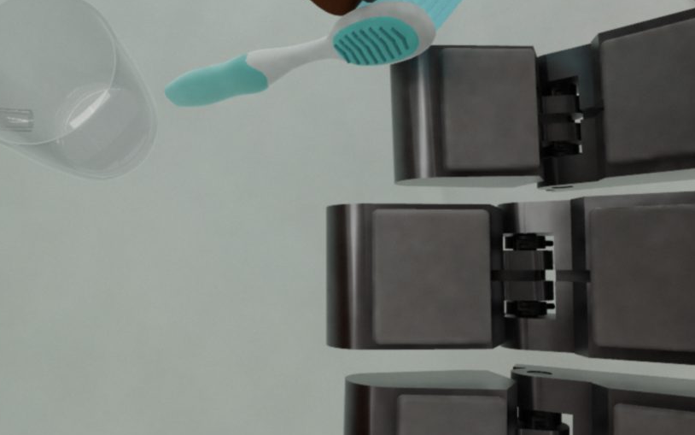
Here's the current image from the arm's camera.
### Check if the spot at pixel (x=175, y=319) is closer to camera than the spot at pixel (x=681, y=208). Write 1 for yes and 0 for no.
0

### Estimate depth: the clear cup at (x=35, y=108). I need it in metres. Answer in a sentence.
The depth is 0.327m.

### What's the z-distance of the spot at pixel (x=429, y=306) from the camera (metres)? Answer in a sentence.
Its depth is about 0.113m.

